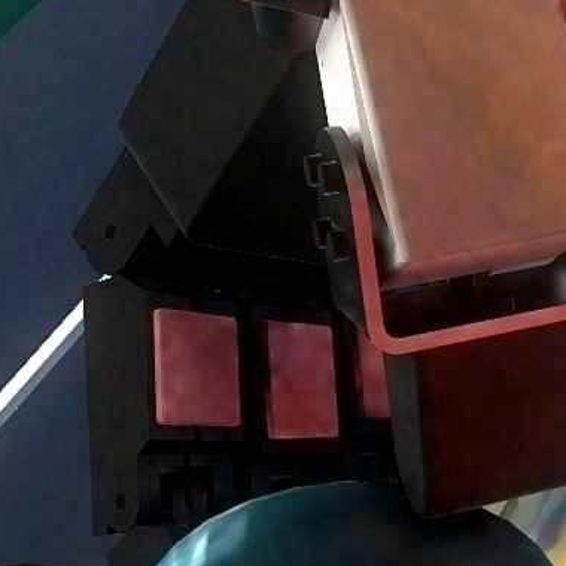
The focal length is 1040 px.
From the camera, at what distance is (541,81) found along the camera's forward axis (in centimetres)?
12.4

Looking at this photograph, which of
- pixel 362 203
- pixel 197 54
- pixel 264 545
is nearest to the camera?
pixel 362 203

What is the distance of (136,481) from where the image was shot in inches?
8.96

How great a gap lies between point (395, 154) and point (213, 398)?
129mm

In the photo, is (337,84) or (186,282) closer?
(337,84)

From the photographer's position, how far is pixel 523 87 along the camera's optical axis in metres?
0.124

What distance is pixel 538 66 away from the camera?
0.408ft

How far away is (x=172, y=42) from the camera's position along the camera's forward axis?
8.81 inches

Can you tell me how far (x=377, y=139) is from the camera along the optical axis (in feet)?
0.396

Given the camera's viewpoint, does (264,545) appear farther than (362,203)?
Yes

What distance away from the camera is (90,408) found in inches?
9.54

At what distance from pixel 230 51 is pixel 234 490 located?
107 mm

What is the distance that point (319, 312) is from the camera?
0.896ft

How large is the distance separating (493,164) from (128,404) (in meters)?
0.132

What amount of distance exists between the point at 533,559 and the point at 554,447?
23 millimetres

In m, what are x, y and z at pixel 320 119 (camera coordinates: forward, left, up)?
(0.211, -0.008, 0.033)

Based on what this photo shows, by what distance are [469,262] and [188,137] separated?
0.101 metres

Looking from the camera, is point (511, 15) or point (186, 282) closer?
point (511, 15)

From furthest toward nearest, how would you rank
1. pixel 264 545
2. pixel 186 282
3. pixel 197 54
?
pixel 186 282 > pixel 197 54 > pixel 264 545

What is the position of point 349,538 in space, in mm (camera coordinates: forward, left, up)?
(139, -9, -35)

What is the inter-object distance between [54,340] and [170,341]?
1153 mm

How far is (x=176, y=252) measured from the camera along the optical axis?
247mm

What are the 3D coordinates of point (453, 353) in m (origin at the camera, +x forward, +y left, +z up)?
(0.126, -0.021, -0.009)
